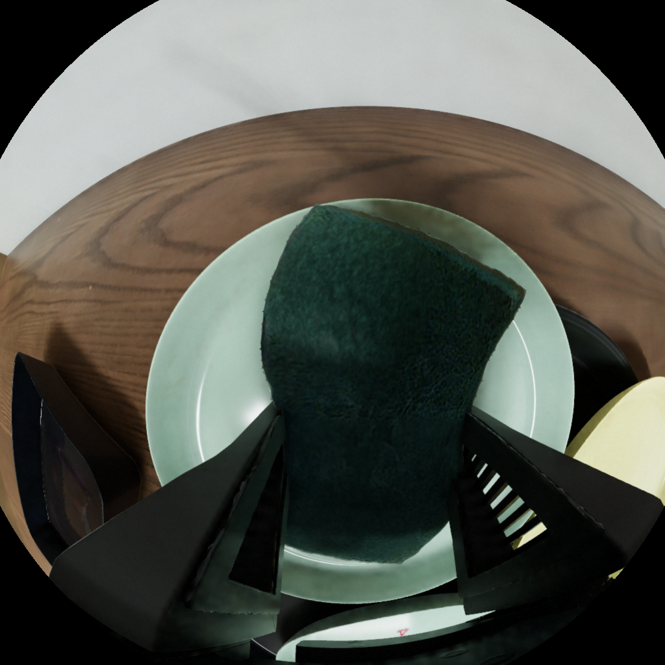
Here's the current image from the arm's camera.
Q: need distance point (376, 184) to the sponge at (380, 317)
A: 116 millimeters
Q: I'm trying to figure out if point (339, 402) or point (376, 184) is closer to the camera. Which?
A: point (339, 402)
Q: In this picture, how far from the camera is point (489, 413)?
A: 97 millimeters
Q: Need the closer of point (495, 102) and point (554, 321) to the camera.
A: point (554, 321)
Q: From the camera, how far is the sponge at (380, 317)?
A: 62 millimeters
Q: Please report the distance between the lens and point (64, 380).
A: 141 millimeters
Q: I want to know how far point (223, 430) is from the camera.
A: 97 millimeters
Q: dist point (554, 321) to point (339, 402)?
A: 94 millimeters
